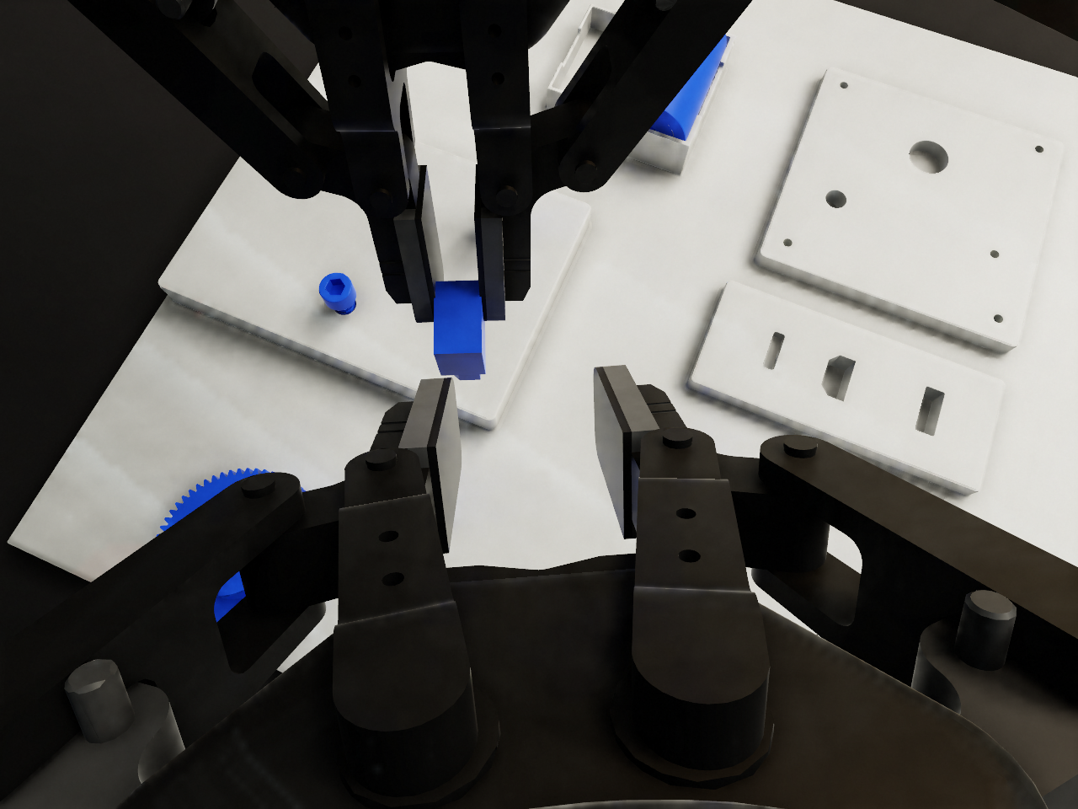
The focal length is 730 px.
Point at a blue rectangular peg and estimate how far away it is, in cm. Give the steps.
Pixel: (452, 297)
Opposite edges: (433, 329), (484, 329)
Size in pixels = 484 - 433 = 51 px
True size ≈ 1.4 cm
Depth = focal length × true size / size in pixels = 730 × 1.4 / 51 = 20.0 cm
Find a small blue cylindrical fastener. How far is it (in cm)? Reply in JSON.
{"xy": [334, 283], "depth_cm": 28.3}
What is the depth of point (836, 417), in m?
0.285
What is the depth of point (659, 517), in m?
0.090
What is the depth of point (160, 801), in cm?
6.3
